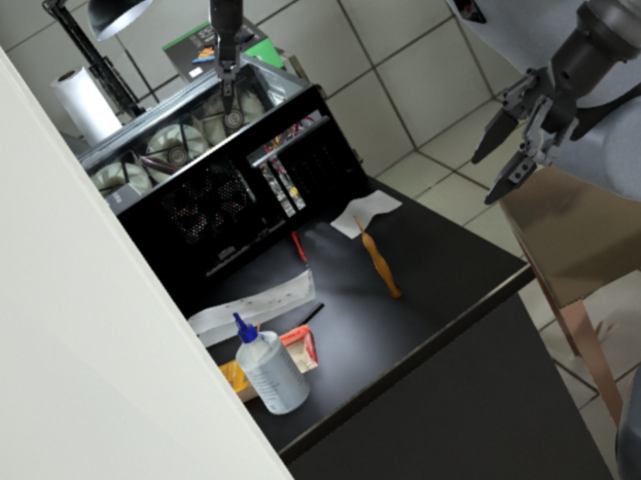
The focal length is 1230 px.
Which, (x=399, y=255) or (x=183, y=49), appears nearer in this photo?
(x=399, y=255)

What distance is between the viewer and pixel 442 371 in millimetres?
1600

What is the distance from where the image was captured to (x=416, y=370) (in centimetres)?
158.4

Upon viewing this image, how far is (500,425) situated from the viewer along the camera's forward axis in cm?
165.9

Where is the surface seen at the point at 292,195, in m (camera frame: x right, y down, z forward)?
(-0.045, -0.072, 2.026)

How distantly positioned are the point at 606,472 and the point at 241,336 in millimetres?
596

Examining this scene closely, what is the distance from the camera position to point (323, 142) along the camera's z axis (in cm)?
196.9

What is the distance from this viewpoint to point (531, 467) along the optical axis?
1700mm

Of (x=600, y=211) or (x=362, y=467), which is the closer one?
(x=362, y=467)

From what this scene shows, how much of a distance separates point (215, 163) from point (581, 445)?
0.696 meters

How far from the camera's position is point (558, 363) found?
105.22 inches

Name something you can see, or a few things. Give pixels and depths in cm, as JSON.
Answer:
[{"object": "white alcohol bottle", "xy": [264, 368], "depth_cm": 153.2}, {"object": "white paper towel sheet", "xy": [364, 212], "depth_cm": 189.5}, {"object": "white paper towel roll", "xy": [77, 95], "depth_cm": 228.4}]

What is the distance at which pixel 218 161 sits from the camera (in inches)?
75.37

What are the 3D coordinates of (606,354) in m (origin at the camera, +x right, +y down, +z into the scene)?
(0.614, 0.246, 2.616)

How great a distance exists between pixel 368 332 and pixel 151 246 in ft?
1.446

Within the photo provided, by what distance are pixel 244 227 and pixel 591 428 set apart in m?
0.918

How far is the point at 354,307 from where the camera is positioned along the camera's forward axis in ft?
5.583
